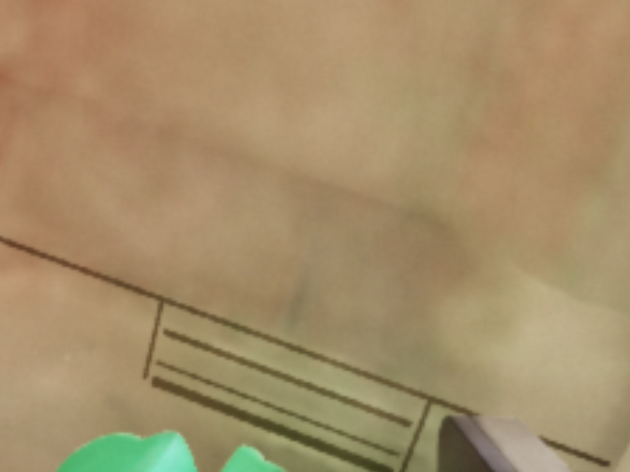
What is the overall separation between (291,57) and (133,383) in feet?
0.161

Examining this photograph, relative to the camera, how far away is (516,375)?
13.0cm

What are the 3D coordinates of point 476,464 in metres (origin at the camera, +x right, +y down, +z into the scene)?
(0.012, 0.018, 0.091)

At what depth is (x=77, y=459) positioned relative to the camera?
108 mm

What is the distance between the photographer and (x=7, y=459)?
6.22 inches

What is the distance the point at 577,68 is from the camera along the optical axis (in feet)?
0.376

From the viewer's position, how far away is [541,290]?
0.410ft

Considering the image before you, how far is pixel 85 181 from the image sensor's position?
136 millimetres

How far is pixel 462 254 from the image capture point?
13.0 centimetres

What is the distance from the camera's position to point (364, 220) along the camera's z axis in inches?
5.20

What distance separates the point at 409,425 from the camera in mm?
137

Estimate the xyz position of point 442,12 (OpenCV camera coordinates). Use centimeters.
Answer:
(1.3, -2.4, 11.9)

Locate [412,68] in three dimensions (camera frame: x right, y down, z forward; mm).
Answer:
(10, -18, 122)
